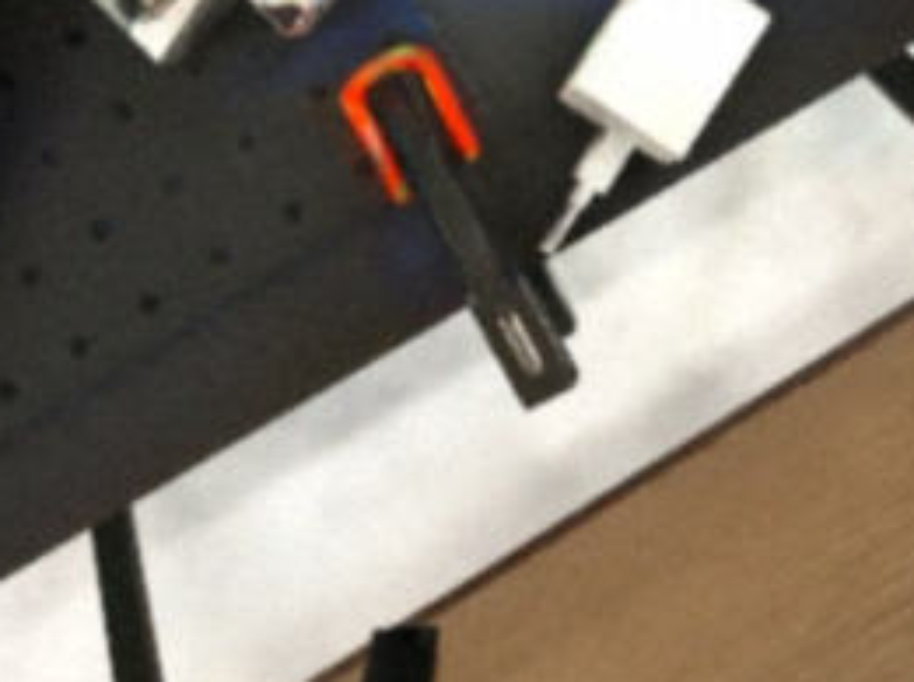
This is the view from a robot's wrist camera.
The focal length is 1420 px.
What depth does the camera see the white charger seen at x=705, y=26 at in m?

Around 0.392 metres.

